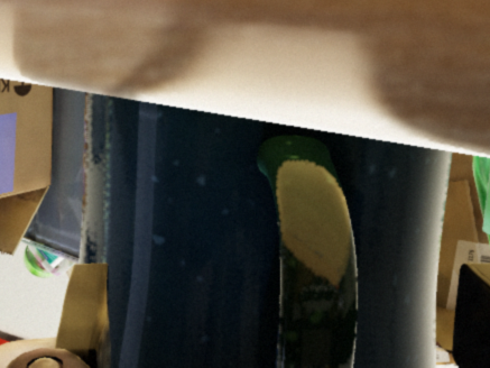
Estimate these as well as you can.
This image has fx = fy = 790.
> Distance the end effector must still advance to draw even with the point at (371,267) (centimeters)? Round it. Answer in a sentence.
Looking down the gripper's axis, the fingertips are behind the point at (371,267) by 1 centimeter.
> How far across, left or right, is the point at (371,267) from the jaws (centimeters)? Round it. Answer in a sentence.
Taken left-right from the claw, the point at (371,267) is located 2 centimeters to the right.
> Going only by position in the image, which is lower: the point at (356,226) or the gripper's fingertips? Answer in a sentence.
In the image, the gripper's fingertips appear lower than the point at (356,226).
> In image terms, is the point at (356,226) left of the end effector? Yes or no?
no
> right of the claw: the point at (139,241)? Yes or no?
no
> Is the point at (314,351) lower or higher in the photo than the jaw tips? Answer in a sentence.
In the photo, the point at (314,351) appears lower than the jaw tips.
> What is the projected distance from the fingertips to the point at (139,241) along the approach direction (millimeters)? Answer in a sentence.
For the fingertips to be even with the point at (139,241), the arm must advance 19 millimeters.
